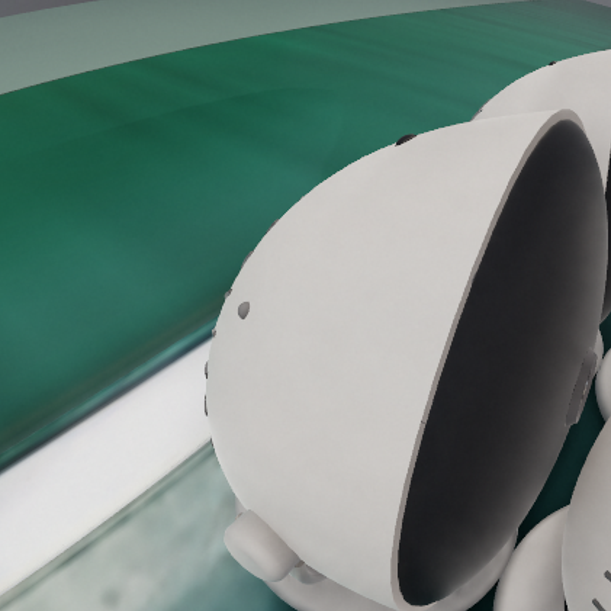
Along the camera's viewing axis, the point at x=128, y=314 is 9.8 inches out.
The photo places the point at x=187, y=96 at a depth of 19.0 inches.
The photo places the point at x=472, y=334 at a depth of 2.6 inches.
Relative to the camera, the point at x=420, y=351 sits at a depth of 2.6 inches.
The range from the camera to the point at x=176, y=317 is 9.9 inches.
The z-distance from the camera to the point at x=275, y=160 is 15.2 inches.
The vector from the point at x=472, y=334 to the point at x=187, y=96 has a length of 19.0 inches.
The distance between the lens and the point at x=510, y=111 is 6.5 inches.
